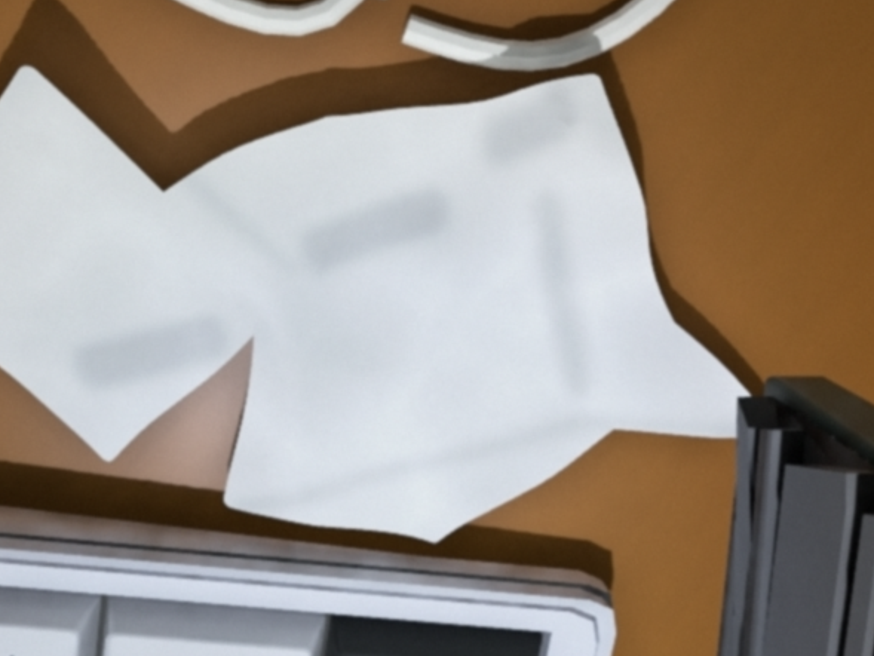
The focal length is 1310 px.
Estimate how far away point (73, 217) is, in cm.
21.2
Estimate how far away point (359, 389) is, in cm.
23.1
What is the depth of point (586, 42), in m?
0.215
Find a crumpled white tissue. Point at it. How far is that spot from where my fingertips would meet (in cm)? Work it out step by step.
Where the fingertips would meet: at (151, 544), depth ≈ 9.4 cm
Crumpled white tissue: at (465, 291), depth ≈ 23.0 cm
Forward = object depth - fingertip depth = 23.0 - 9.4 = 13.6 cm
Right of the fingertips ≈ 4.2 cm
Down from the fingertips ≈ -3.0 cm
Total distance = √(forward² + right² + down²) = √(13.6² + 4.2² + (-3.0)²) = 14.5 cm
